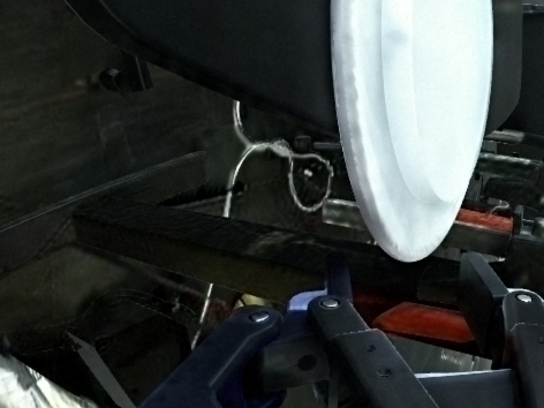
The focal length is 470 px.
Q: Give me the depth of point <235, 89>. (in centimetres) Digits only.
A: 9.5
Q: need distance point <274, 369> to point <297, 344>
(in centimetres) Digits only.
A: 0.9
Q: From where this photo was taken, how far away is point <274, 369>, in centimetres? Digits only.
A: 11.7
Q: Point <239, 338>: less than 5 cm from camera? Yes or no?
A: No.
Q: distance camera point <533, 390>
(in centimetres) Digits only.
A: 7.4
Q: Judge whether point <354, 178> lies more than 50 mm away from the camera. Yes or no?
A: Yes.
